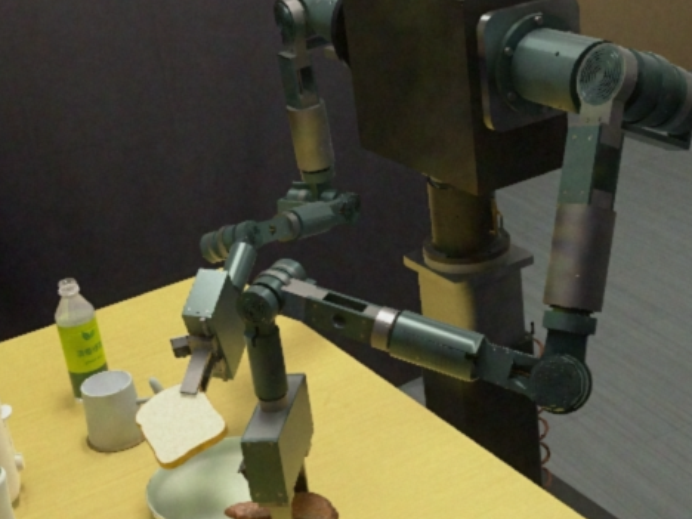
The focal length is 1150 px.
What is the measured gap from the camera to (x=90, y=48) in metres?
2.511

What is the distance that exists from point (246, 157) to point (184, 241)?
0.827 ft

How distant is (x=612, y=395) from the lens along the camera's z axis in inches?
122.76

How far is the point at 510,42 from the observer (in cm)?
143.6

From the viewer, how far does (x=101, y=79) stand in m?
2.546

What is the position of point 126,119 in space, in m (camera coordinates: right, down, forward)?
(-0.495, -0.317, 2.614)

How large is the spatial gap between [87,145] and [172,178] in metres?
0.231

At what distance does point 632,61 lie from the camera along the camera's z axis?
4.135 ft

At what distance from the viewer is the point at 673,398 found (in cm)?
306.6

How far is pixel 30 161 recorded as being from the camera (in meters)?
2.552

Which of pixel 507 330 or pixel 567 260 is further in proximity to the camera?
pixel 507 330

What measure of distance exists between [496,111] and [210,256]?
0.542 m

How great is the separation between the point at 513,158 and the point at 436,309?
321mm

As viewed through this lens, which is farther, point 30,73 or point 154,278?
point 154,278

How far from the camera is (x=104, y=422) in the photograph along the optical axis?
1.739 metres

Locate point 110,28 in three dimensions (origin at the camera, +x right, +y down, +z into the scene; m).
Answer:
(-0.514, -0.504, 2.532)

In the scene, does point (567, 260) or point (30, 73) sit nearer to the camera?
point (567, 260)
